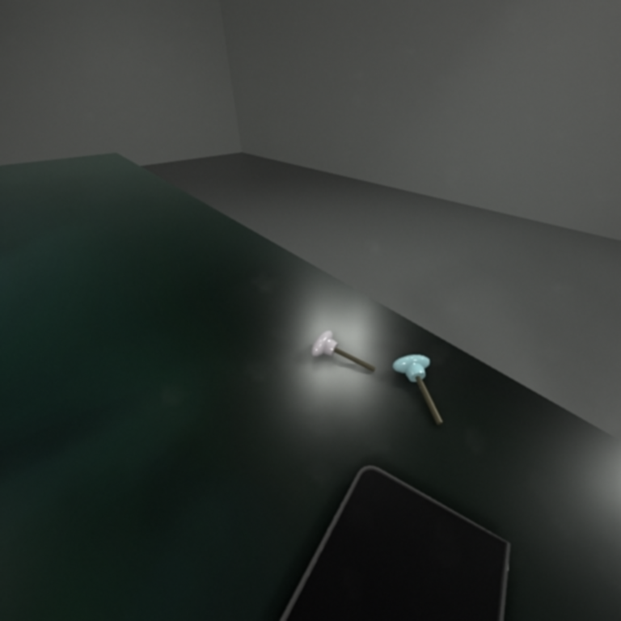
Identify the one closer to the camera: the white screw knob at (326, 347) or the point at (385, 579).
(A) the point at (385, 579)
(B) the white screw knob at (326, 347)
A
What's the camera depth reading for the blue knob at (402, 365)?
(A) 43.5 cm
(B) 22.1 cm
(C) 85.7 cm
B
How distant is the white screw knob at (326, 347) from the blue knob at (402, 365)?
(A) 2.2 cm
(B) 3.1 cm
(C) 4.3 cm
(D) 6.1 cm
D
